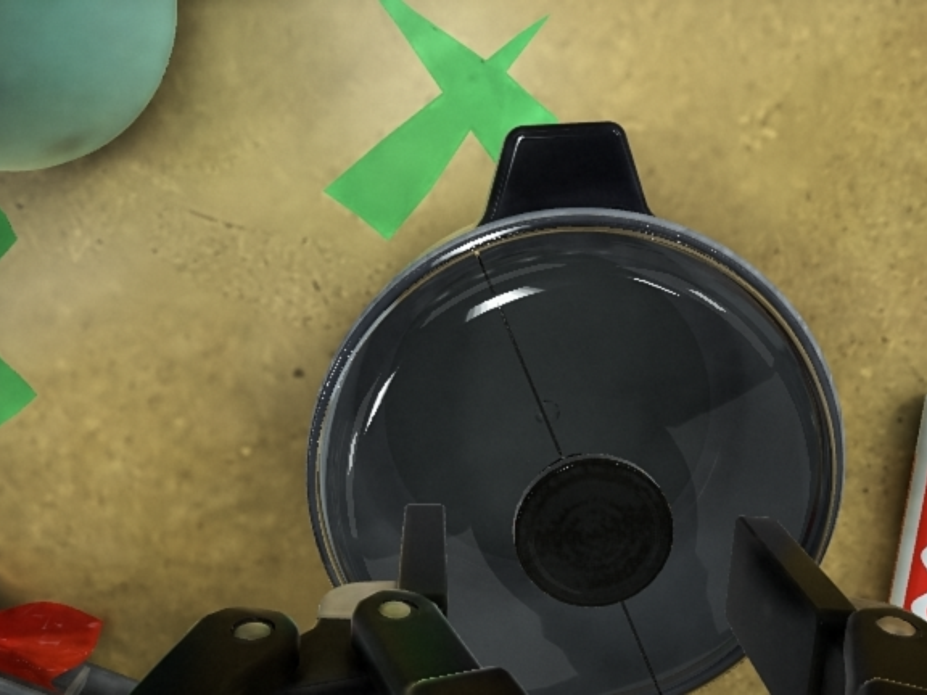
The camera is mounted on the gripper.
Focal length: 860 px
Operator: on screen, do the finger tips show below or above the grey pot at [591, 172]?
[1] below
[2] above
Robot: 1
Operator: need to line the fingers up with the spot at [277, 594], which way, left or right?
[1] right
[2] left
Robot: 2
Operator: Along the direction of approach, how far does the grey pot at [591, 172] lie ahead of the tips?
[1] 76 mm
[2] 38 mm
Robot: 2
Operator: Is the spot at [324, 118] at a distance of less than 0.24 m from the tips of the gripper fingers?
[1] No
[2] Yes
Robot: 2
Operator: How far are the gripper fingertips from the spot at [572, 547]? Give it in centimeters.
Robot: 0.6 cm.
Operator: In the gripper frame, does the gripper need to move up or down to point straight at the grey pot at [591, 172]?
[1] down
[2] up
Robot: 2
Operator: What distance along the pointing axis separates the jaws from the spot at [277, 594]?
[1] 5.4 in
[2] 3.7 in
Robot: 2
